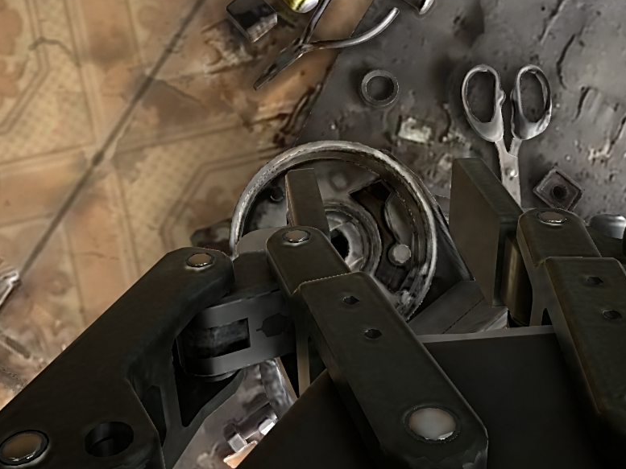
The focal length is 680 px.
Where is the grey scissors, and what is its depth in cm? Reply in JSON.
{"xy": [524, 127], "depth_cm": 46.5}
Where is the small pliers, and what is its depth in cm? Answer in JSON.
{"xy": [277, 68], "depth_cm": 47.4}
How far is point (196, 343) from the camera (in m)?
0.121
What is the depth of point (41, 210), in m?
0.476
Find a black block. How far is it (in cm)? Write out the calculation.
Pixel: (259, 17)
Edge pixels: (236, 27), (266, 1)
Size in the image = sqrt((266 - 236)**2 + (27 - 1)**2) = 40 px
True size ~ 2.8 cm
Distance from the camera = focal length * true size / size in the image = 680 * 2.8 / 40 = 47.6 cm
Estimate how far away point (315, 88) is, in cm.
48.2
